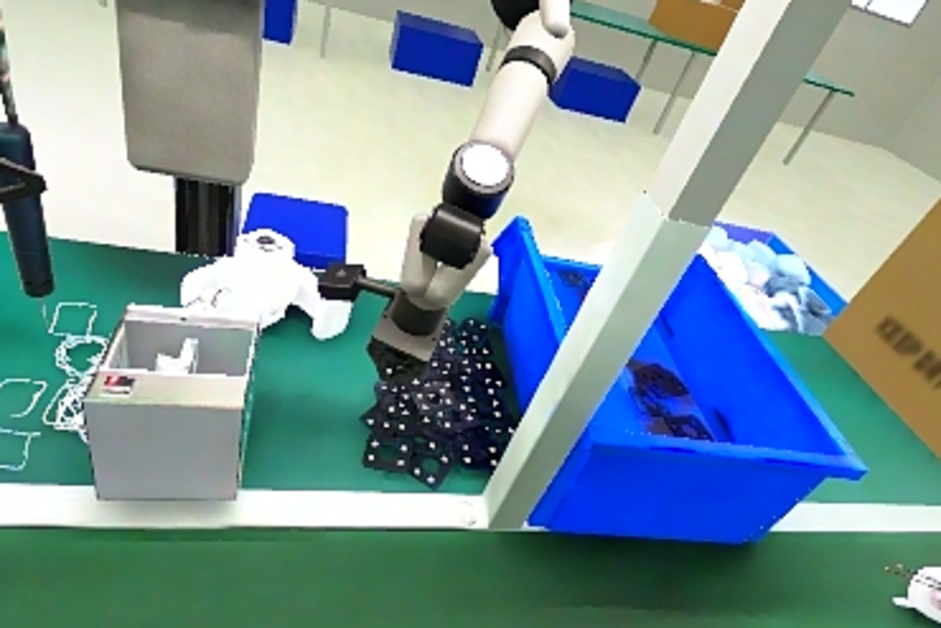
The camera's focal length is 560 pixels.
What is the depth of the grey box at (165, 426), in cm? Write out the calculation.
Actual span ≈ 19.1 cm
Edges: (159, 500), (177, 307)
Apparent span = √((177 - 159)² + (500 - 307)²) = 194 px
Depth = focal length × actual span / apparent span = 560 × 19.1 / 194 = 55.1 cm
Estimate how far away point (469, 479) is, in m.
0.683
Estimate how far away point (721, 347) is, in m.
0.822
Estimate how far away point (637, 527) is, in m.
0.664
